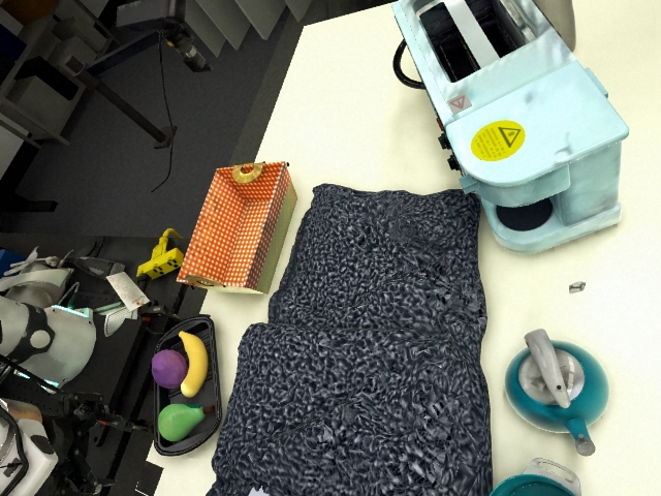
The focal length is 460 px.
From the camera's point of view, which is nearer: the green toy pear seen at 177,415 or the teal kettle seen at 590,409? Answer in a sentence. Weighing the green toy pear seen at 177,415 against the teal kettle seen at 590,409 for camera distance, the nearer is the teal kettle.
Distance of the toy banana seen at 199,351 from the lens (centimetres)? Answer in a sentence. Measured from the camera, the toy banana seen at 199,351 is 88.6 cm away.
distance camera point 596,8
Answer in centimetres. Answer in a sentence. The estimated depth of point 596,8 from the camera is 85.1 cm.
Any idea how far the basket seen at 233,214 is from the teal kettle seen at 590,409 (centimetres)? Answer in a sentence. A straight line from the basket seen at 233,214 to the teal kettle seen at 590,409 would be 75.4 cm long.
